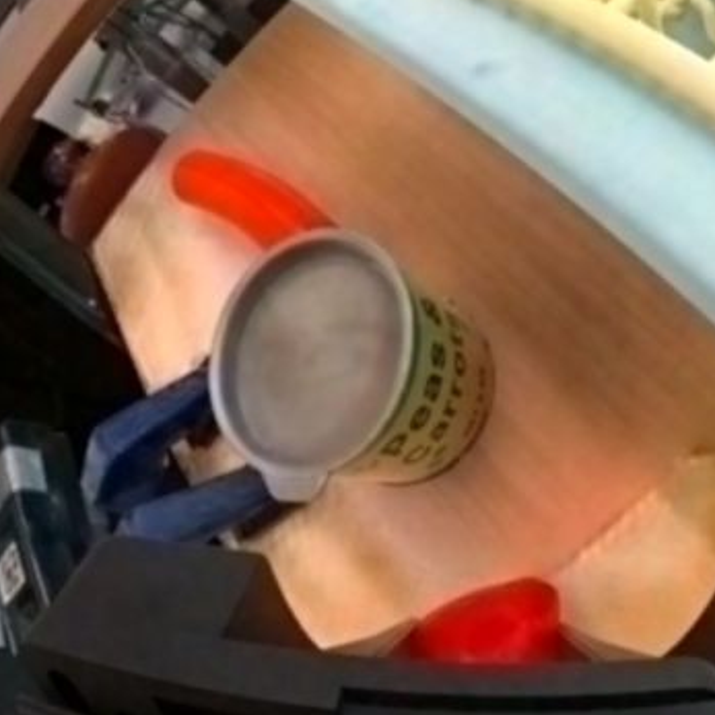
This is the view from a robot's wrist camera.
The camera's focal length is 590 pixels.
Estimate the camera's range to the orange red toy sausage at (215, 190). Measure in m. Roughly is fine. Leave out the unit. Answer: 0.23
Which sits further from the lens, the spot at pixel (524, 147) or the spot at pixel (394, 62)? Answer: spot at pixel (394, 62)
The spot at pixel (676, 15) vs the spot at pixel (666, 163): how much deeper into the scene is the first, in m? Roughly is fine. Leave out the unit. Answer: 0.04
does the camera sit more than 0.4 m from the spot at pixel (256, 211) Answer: No
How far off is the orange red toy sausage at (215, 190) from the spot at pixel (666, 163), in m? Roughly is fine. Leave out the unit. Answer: 0.19
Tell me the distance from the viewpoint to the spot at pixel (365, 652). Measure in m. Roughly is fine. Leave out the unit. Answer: 0.10
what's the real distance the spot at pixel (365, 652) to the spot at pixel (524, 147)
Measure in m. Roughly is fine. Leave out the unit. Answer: 0.10
